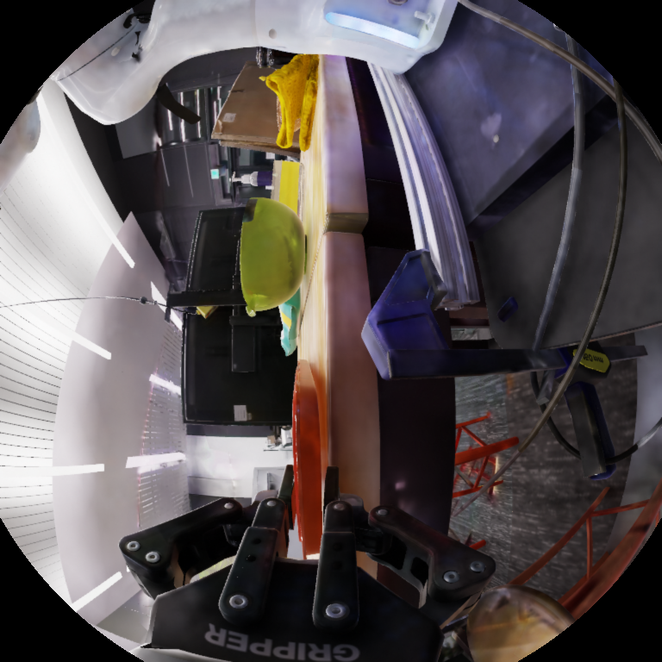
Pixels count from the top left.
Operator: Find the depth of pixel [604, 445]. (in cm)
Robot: Approx. 9.1 cm
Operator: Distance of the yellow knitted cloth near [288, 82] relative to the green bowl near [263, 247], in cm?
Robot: Approx. 27.1 cm
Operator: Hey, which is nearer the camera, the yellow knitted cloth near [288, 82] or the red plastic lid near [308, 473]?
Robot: The red plastic lid
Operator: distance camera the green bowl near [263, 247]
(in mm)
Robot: Approx. 318 mm
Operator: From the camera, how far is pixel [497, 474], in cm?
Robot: Approx. 7.7 cm
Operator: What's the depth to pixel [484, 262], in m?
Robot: Approx. 0.159 m
